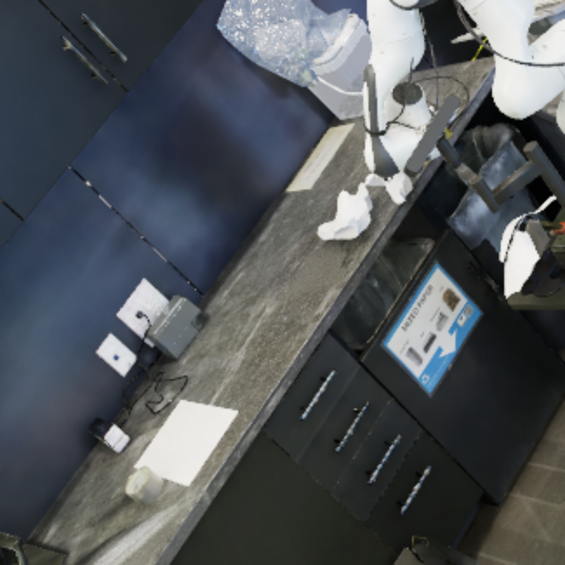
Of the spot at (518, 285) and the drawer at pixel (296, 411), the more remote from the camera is the drawer at pixel (296, 411).
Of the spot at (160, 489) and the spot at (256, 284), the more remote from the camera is the spot at (256, 284).
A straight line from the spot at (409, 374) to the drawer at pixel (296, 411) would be 0.37 meters long.
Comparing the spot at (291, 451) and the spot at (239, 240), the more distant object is the spot at (239, 240).
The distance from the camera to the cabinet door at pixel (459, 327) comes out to 3.05 meters.
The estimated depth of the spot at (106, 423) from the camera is 3.00 meters.
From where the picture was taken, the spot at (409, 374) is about 2.95 meters away.
